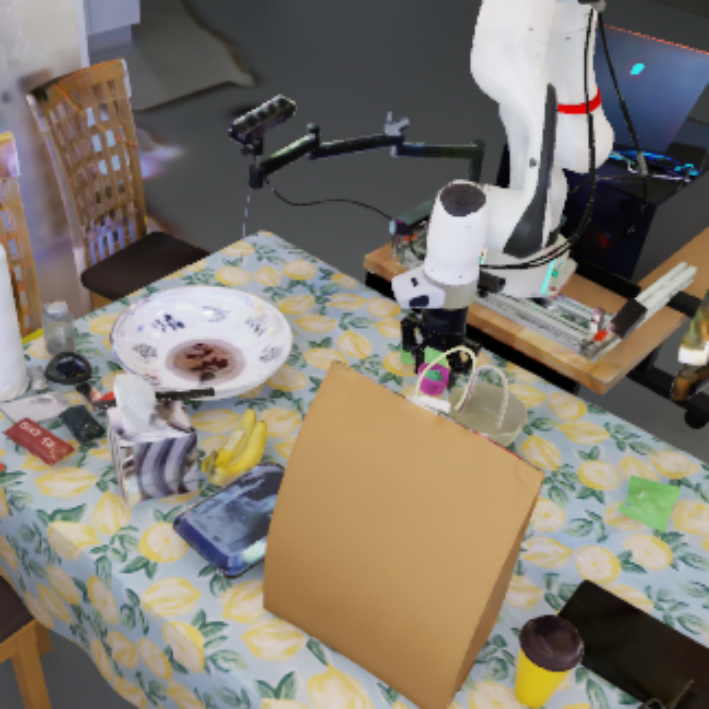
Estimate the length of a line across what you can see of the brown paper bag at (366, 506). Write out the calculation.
Real size ~ 31.8 cm
Edges: (282, 478), (515, 556)
Size in the image = sqrt((515 - 282)**2 + (556 - 478)**2) = 246 px
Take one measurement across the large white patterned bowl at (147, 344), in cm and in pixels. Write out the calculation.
Real size ~ 33.8 cm
Edges: (109, 342), (293, 342)
Size in the image = 293 - 109 = 184 px
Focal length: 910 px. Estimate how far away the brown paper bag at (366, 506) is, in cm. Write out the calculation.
Distance from the camera = focal length * real size / size in the image = 910 * 31.8 / 246 = 117.6 cm
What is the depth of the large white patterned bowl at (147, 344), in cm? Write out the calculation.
Distance from the camera = focal length * real size / size in the image = 910 * 33.8 / 184 = 167.2 cm
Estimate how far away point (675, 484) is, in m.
1.61
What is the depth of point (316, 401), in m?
1.19
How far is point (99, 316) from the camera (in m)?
1.85
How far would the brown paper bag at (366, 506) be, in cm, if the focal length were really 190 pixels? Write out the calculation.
Distance from the camera = focal length * real size / size in the image = 190 * 31.8 / 246 = 24.6 cm
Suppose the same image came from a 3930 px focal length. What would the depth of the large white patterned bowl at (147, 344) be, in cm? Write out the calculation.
Distance from the camera = focal length * real size / size in the image = 3930 * 33.8 / 184 = 721.9 cm
